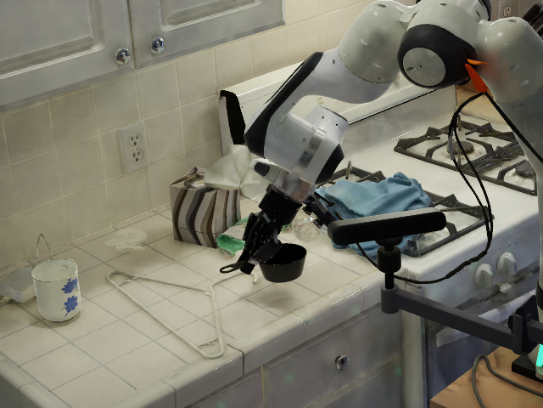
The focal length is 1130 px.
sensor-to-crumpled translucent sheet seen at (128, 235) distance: 2.48 m
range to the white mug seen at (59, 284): 2.15 m
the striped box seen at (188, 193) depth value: 2.41 m
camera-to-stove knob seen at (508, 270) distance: 2.44 m
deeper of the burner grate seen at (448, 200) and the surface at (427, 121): The surface at (427, 121)
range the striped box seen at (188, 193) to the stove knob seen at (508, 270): 0.71 m
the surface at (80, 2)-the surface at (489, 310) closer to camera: The surface at (80, 2)
